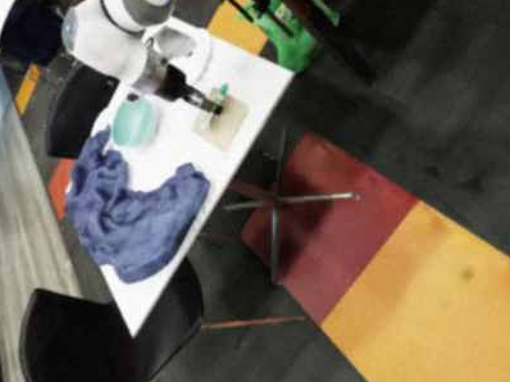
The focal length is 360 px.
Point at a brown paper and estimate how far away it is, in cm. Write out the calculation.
Position in the image: (221, 131)
Edges: (208, 137), (232, 96)
Apparent size = sqrt((232 - 208)**2 + (137 - 96)**2) = 48 px
Real size ~ 11.6 cm
Distance = focal length * real size / apparent size = 360 * 11.6 / 48 = 87.0 cm
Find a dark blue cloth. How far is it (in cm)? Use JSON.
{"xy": [162, 221], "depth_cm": 83.4}
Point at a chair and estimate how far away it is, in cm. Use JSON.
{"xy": [86, 344], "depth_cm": 128.5}
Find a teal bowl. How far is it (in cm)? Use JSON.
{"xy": [133, 126], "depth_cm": 114.7}
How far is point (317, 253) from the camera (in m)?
1.478
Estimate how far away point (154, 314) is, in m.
1.378
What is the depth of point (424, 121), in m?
1.311
